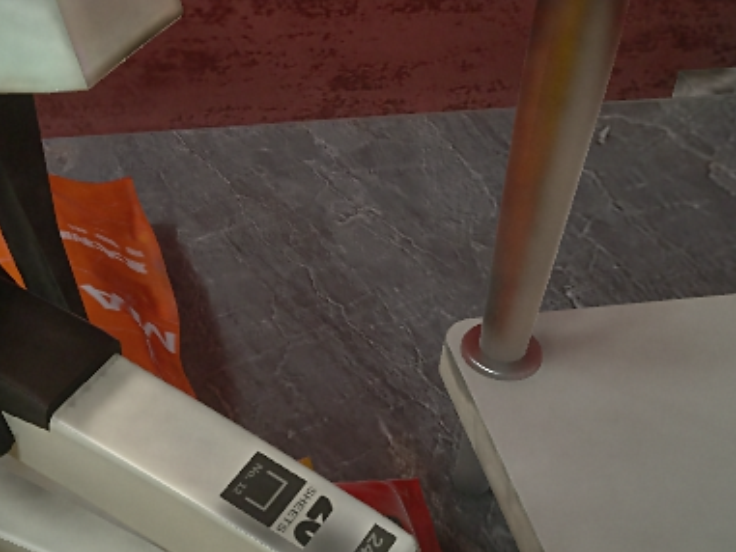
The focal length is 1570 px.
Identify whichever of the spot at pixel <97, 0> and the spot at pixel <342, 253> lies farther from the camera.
the spot at pixel <342, 253>

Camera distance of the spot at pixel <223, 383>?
The depth is 619 mm.

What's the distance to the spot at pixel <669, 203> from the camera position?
Depth: 753 mm.

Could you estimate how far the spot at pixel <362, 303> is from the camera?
It's about 667 mm away.

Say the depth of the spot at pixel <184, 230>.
Around 692 mm.

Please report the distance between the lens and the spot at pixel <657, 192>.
Estimated at 759 mm.

